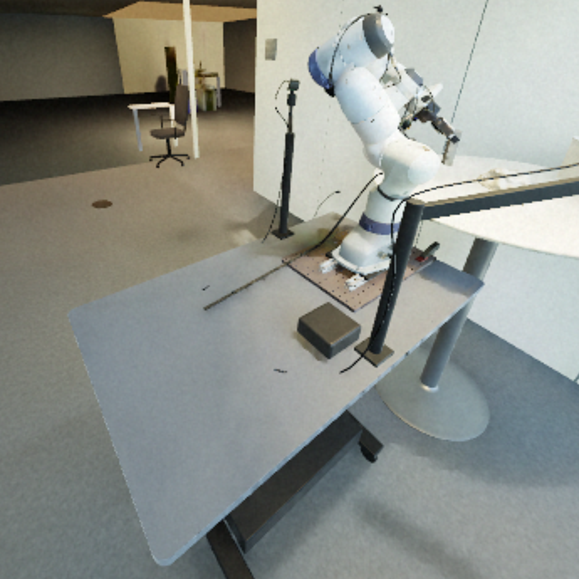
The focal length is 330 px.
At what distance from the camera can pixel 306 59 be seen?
243.6cm

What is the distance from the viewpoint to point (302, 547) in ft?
4.558

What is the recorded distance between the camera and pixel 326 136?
2630 mm

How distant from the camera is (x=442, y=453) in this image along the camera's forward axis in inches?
67.84

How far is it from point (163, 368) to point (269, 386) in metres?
0.242

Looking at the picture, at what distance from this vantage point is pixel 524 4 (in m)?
1.455

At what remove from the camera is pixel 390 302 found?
0.758 meters

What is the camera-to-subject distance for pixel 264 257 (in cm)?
114.0

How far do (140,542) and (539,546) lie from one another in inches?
55.28

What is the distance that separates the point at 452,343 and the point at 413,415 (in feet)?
1.291

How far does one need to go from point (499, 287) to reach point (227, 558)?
6.281 ft

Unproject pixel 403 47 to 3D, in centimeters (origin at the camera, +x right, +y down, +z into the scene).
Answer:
(68.2, -156.0, 188.9)

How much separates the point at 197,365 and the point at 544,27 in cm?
205.6

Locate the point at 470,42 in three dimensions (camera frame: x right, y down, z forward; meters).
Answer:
(0.933, -1.358, 1.660)

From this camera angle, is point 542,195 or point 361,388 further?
point 361,388

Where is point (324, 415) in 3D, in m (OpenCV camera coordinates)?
(0.047, 0.224, 0.745)

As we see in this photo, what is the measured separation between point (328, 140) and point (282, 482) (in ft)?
7.804

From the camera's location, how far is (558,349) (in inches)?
83.06

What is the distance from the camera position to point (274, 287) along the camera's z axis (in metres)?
1.024
